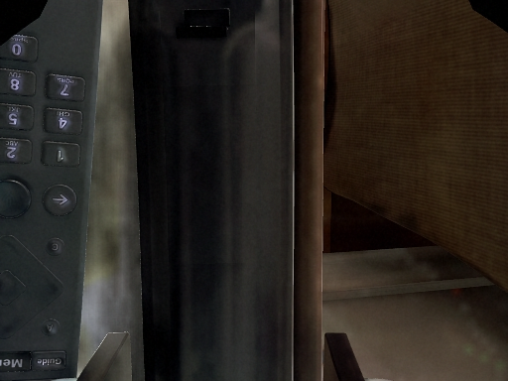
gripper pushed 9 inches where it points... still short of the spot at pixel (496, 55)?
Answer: Yes.
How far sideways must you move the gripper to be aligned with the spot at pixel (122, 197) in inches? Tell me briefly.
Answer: Roughly 1.4 inches to the left for the spot at pixel (122, 197).
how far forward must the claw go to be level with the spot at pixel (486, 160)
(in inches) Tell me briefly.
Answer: Around 12.8 inches to go.
